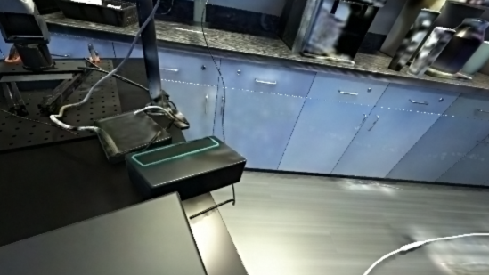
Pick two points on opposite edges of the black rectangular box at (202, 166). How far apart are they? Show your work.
Actual size ≈ 19.8 cm
Opposite edges: (131, 182), (244, 157)
Apparent size = sqrt((244 - 131)^2 + (182 - 157)^2) = 116 px
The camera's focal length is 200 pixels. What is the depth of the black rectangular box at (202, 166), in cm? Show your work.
Distance from the camera = focal length * actual size / apparent size = 200 * 19.8 / 116 = 34.1 cm
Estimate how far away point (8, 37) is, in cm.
49.0
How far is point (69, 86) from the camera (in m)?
0.524
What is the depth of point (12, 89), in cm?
47.2
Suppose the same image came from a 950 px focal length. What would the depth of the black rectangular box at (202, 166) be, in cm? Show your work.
Distance from the camera = focal length * actual size / apparent size = 950 * 19.8 / 116 = 162.2 cm
